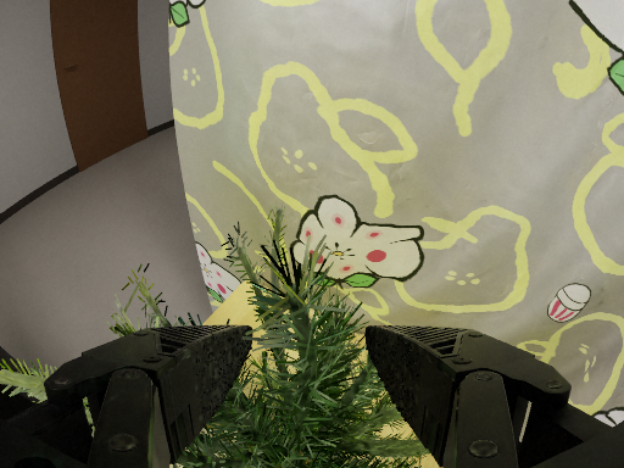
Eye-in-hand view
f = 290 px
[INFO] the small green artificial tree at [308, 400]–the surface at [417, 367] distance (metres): 0.057
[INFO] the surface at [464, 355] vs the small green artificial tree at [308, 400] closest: surface at [464, 355]
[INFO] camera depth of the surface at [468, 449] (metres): 0.026
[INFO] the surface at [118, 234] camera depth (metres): 1.642
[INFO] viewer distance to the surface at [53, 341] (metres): 1.003
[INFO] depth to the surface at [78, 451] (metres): 0.031
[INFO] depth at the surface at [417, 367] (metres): 0.075
